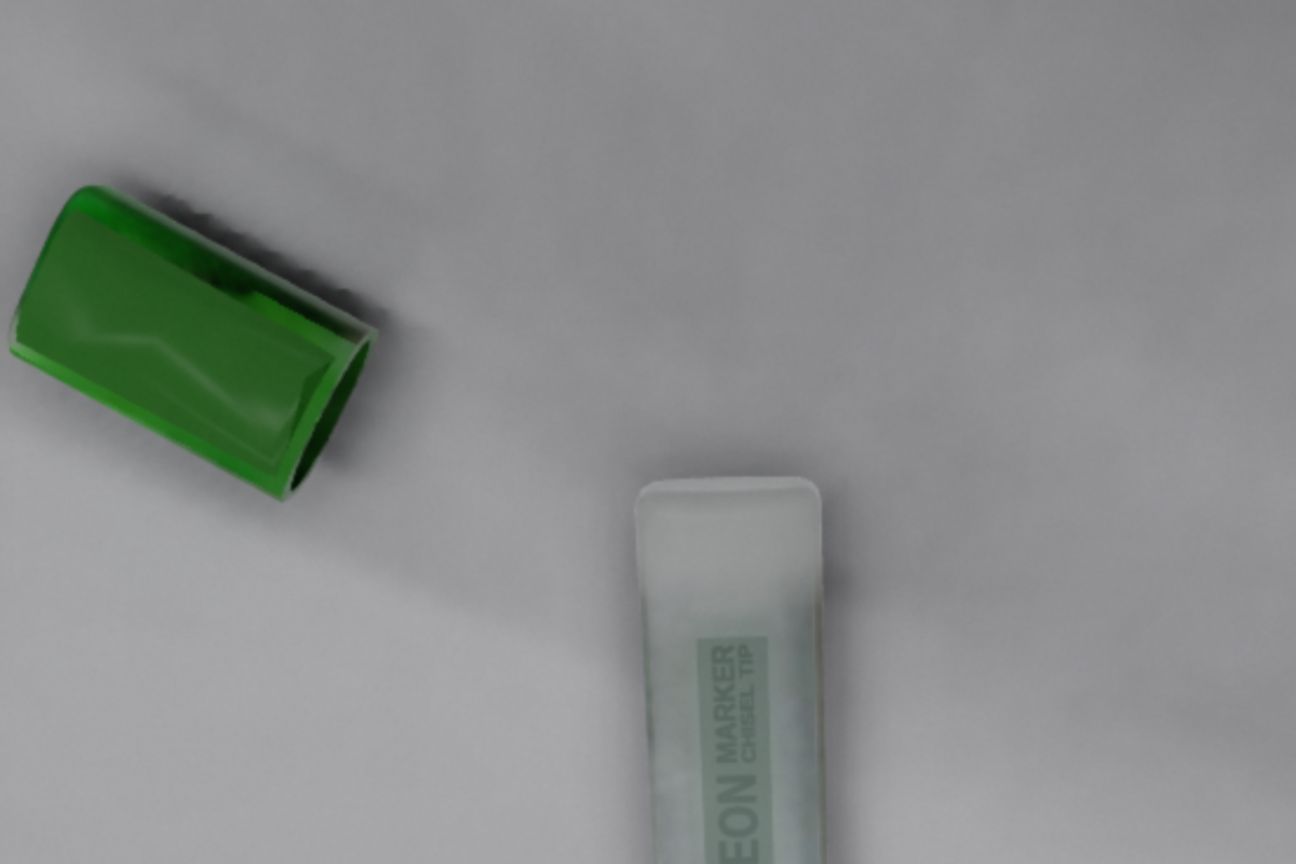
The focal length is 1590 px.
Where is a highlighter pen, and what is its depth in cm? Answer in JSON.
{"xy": [719, 583], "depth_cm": 19.9}
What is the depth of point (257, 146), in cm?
19.9
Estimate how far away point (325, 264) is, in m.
0.203
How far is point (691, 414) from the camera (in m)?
0.208
